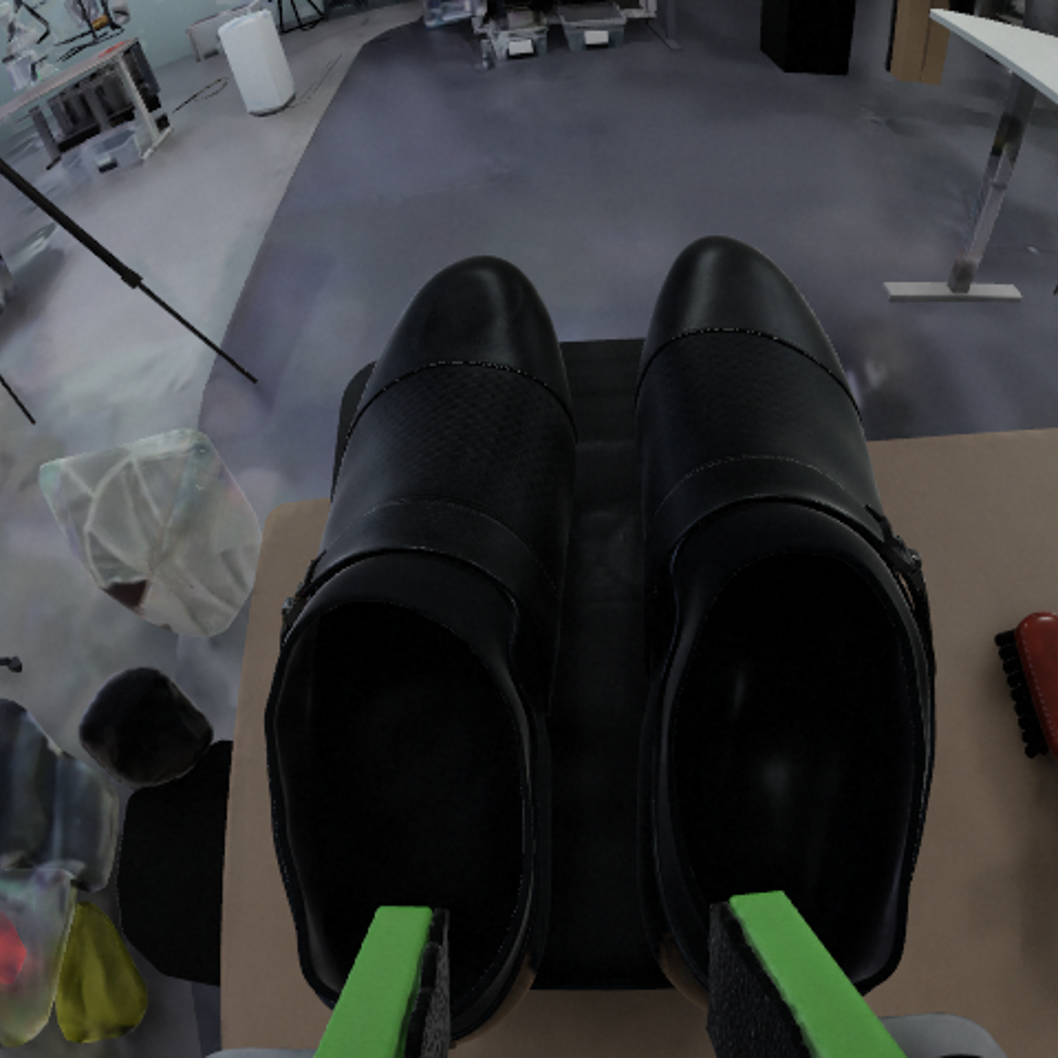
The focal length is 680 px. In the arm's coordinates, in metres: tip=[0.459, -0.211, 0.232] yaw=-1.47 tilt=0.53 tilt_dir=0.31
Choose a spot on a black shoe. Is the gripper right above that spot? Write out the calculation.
Black shoe: at (433, 823)
Going straight down, the gripper lands at: (600, 928)
Gap right in the picture ≈ -0.050 m
Gap up in the picture ≈ 0.034 m
Picture right, in the arm's axes = (cos(yaw), sin(yaw)) = (cos(-1.47), sin(-1.47)) = (0.101, -0.995)
Picture up, in the arm's axes = (-sin(yaw), cos(yaw)) = (0.995, 0.101)
Move = gap right × picture right + gap up × picture up = -0.050 × (0.101, -0.995) + 0.034 × (0.995, 0.101) = (0.029, 0.053) m
New position = tip + move = (0.459, -0.211) + (0.029, 0.053) = (0.488, -0.158) m
Length of the move = √(0.029² + 0.053²) = 0.060 m
Lined up (within 0.02 m)? 0.060 ≥ 0.02, so no
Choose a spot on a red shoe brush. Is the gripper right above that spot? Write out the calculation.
Red shoe brush: at (1056, 699)
Going straight down, the gripper lands at: (600, 928)
Gap right in the picture ≈ 0.232 m
Gap up in the picture ≈ 0.073 m
Picture right, in the arm's axes = (cos(yaw), sin(yaw)) = (cos(-1.47), sin(-1.47)) = (0.101, -0.995)
Picture up, in the arm's axes = (-sin(yaw), cos(yaw)) = (0.995, 0.101)
Move = gap right × picture right + gap up × picture up = 0.232 × (0.101, -0.995) + 0.073 × (0.995, 0.101) = (0.096, -0.223) m
New position = tip + move = (0.459, -0.211) + (0.096, -0.223) = (0.555, -0.434) m
Length of the move = √(0.096² + (-0.223)²) = 0.243 m
Lined up (within 0.02 m)? 0.243 ≥ 0.02, so no
